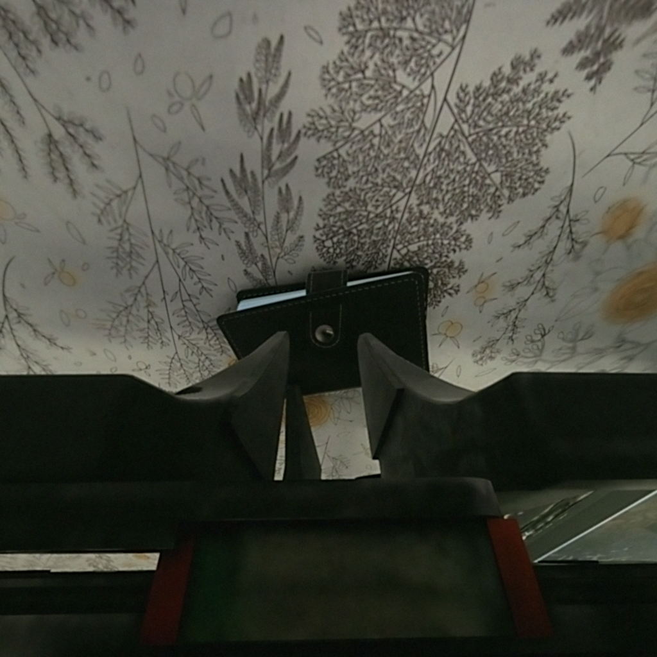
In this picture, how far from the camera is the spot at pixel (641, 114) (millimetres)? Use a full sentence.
The estimated depth of the spot at pixel (641, 114) from the camera is 127 millimetres.
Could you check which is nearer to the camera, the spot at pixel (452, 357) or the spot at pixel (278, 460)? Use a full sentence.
Checking the spot at pixel (452, 357) against the spot at pixel (278, 460), the one with less depth is the spot at pixel (452, 357).
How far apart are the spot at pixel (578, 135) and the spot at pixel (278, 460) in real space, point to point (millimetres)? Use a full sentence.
The 3D distance between the spot at pixel (578, 135) and the spot at pixel (278, 460) comes to 285 millimetres.
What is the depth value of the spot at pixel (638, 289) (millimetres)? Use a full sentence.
From the viewpoint of this photo, the spot at pixel (638, 289) is 176 millimetres away.
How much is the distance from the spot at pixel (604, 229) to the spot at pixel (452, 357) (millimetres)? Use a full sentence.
The distance of the spot at pixel (604, 229) from the spot at pixel (452, 357) is about 101 millimetres.
